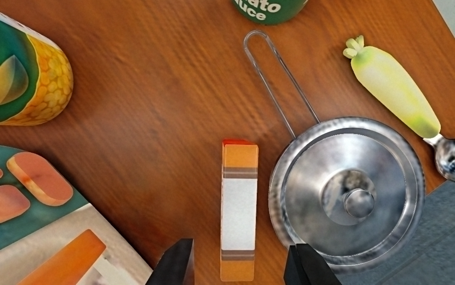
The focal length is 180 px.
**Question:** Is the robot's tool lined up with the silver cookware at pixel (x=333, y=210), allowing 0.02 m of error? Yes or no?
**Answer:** no

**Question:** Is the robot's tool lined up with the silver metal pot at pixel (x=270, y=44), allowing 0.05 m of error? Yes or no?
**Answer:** no

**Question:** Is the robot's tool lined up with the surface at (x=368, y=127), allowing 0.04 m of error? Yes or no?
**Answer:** no

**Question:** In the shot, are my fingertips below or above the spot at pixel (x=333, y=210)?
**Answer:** below

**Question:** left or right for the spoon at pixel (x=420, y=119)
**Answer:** right

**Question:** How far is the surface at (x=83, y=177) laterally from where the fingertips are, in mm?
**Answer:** left: 114 mm

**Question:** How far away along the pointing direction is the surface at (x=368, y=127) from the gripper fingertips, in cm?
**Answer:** approx. 4.3 cm

